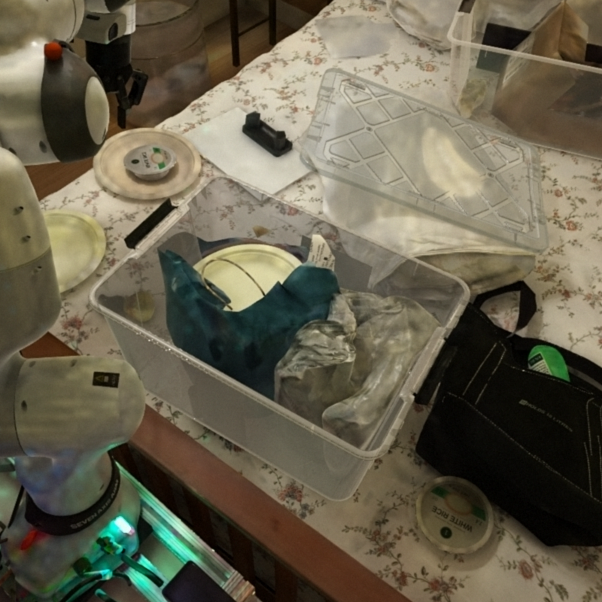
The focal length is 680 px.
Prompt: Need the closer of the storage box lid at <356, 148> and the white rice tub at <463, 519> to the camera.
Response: Pretty sure it's the white rice tub.

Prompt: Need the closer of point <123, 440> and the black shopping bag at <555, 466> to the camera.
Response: Pretty sure it's point <123, 440>.

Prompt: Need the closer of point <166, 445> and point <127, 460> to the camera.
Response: Pretty sure it's point <166, 445>.

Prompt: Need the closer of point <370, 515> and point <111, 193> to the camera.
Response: Pretty sure it's point <370, 515>.

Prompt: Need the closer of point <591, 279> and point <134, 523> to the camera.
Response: Pretty sure it's point <134, 523>.

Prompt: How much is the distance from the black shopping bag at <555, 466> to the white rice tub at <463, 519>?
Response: Approximately 169 mm.

